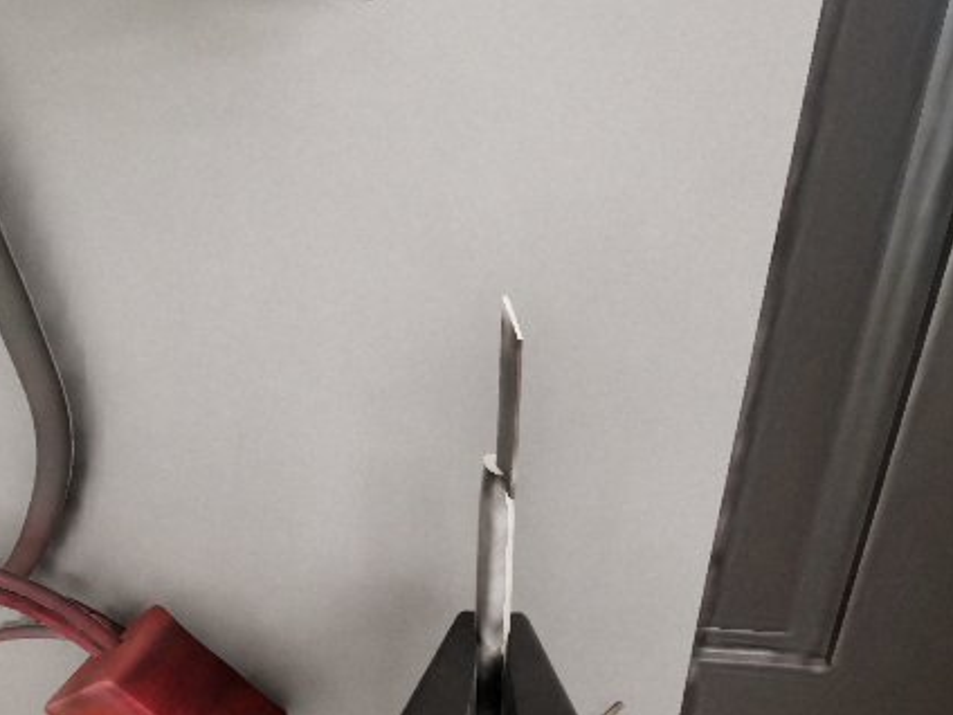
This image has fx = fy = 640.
> How far is the red connector at (135,686) laterally from where the fingertips are? No need to be exact.
7 cm to the left
> how far do the fingers have to go forward to get to the red wire at (28,630)
No need to be exact.
Approximately 4 cm
> How far up or down in the gripper frame must the TCP shift to be aligned with the red connector at (135,686)? No need to be exact.
3 cm down
> How big is the sideways gap from the hand to the red wire at (28,630), and which way? No need to be exact.
11 cm to the left
> Forward gap along the gripper's pointing direction between gripper tips and the red connector at (135,686)? No need to be exact.
Approximately 2 cm
